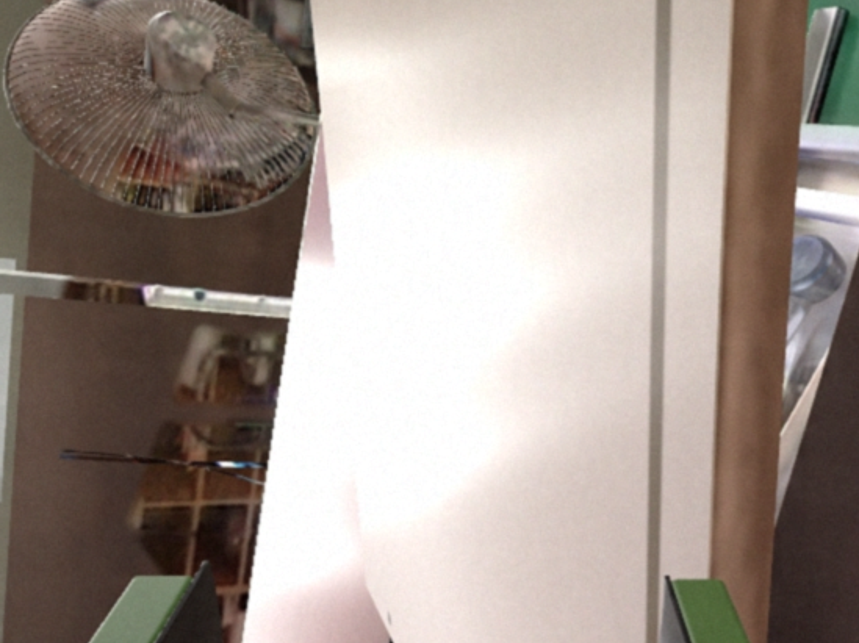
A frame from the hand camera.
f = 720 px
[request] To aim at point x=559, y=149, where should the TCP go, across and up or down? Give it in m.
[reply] Right by 0.022 m and up by 0.049 m.
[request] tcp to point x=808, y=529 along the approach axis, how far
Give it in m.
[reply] 0.106 m.
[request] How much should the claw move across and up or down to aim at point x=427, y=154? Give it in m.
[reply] Left by 0.020 m and up by 0.039 m.
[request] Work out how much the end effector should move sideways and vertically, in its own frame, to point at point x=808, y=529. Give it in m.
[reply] Right by 0.097 m and down by 0.059 m.
